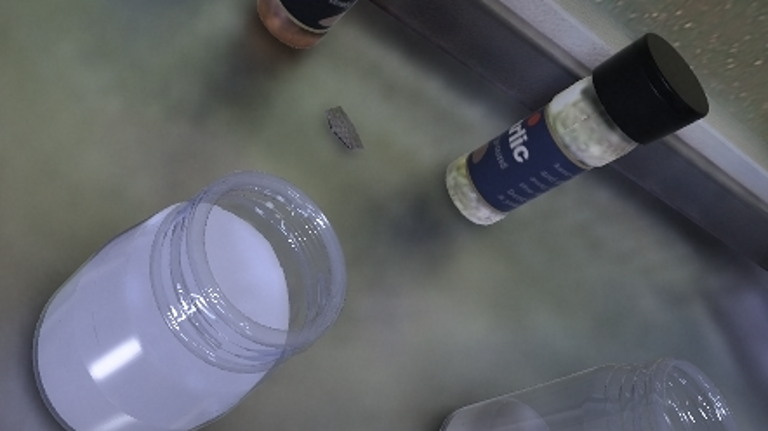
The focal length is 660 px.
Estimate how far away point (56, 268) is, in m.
0.202
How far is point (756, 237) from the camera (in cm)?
52.7
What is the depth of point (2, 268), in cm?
19.3
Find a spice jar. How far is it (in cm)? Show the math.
Position in the image: (567, 145)
Edges: (458, 208), (608, 113)
Size in pixels = √((608 - 458)² + (208 - 113)²) = 178 px
Real size ≈ 8.5 cm
Distance from the camera = focal length × real size / size in pixels = 660 × 8.5 / 178 = 31.5 cm
